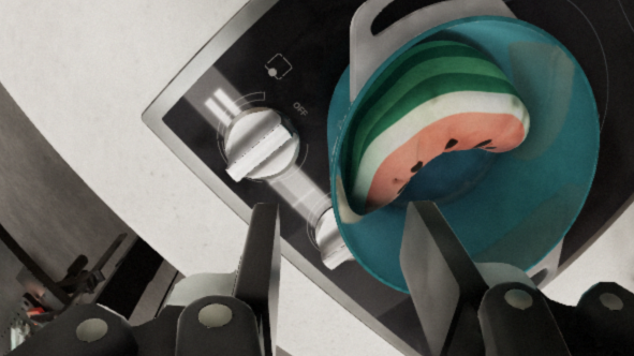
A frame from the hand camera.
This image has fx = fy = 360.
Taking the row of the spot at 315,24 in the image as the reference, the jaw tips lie below it.
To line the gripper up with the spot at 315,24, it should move 0.2 in to the left and 2.2 in up.
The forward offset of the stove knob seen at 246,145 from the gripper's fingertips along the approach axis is 3.9 in.
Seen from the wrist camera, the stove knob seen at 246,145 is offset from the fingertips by 1.6 in to the left.
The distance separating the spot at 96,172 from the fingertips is 7.4 in.
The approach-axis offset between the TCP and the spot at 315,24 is 4.3 in.
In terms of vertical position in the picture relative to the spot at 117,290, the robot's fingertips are further up.
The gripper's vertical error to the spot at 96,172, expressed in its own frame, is 1.2 in down.
